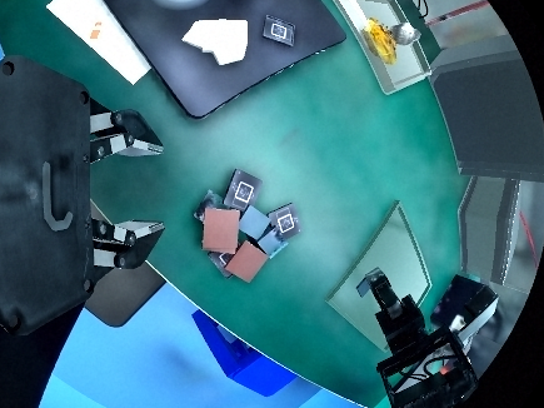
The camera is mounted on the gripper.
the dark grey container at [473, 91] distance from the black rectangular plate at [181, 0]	55.1 cm
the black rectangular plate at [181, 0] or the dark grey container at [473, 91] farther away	The dark grey container
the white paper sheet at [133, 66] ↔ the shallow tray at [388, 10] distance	50.5 cm
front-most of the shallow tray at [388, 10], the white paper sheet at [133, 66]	The white paper sheet
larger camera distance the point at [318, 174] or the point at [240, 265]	The point at [318, 174]
